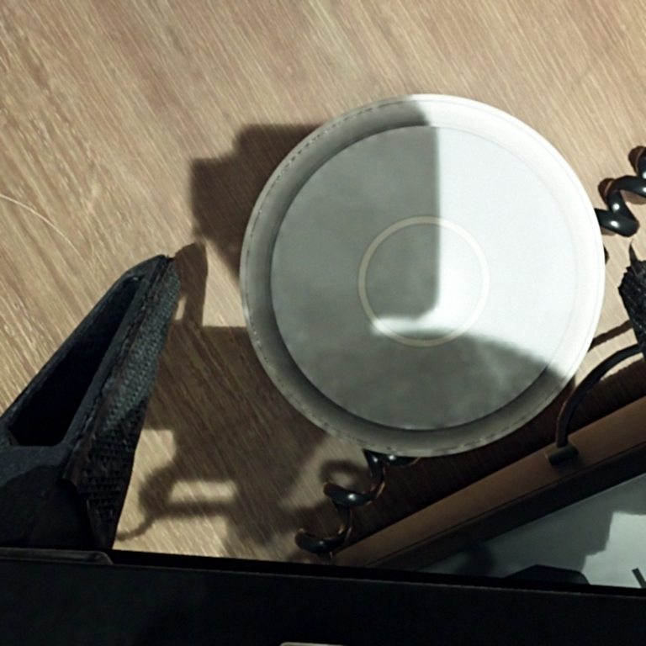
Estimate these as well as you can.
How distant is the spot at (155, 96) from the spot at (385, 410)?
(A) 123 millimetres
(B) 259 millimetres
A
Between the spot at (385, 410) and the spot at (18, 485), which is further from where the shot was taken?
(A) the spot at (18, 485)
(B) the spot at (385, 410)
B
Checking: how far is the spot at (239, 49) from my camera right now?
(A) 165 millimetres
(B) 284 millimetres
A
